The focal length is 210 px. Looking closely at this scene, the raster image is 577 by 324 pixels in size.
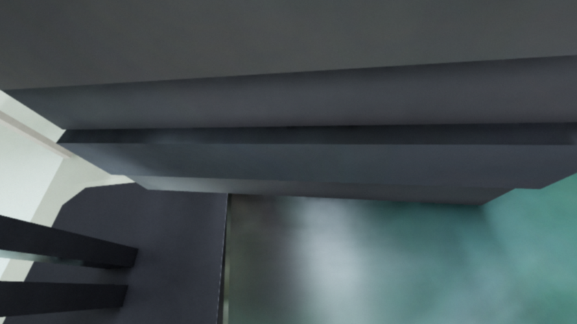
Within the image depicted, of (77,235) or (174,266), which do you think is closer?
(77,235)

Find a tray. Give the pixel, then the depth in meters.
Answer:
(474, 165), 0.086 meters

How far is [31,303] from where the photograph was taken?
1.177ft

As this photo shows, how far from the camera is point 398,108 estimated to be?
74 millimetres

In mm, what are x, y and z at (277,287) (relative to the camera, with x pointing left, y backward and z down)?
(7, -116, 68)

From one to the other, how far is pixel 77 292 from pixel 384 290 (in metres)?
0.635

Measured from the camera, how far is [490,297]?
107 millimetres

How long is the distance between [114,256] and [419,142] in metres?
0.723

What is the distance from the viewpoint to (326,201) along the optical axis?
13.8cm

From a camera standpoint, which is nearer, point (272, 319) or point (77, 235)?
point (272, 319)

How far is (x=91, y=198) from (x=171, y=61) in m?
0.959

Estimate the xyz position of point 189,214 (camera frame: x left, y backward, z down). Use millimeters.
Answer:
(315, -659, 164)

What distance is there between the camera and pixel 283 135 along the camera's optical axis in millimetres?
85

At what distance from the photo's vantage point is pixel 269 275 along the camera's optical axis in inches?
4.68

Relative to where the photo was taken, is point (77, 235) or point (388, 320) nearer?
point (388, 320)

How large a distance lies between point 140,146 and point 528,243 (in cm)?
20.0

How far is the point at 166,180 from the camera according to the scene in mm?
136

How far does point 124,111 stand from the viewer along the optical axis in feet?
0.281
